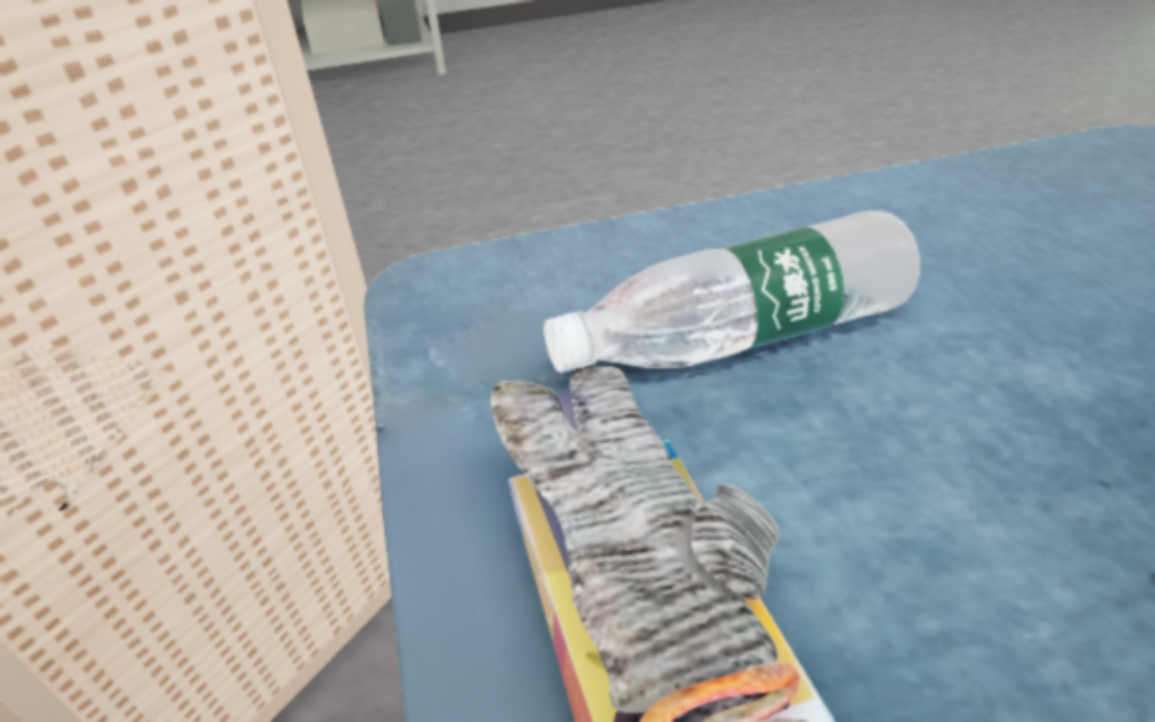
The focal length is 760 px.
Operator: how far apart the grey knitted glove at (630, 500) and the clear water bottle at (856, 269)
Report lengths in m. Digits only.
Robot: 0.227
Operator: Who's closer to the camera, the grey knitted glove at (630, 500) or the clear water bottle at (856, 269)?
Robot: grey knitted glove
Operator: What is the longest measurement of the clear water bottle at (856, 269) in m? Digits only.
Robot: 0.205
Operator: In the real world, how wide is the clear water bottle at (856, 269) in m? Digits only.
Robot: 0.062
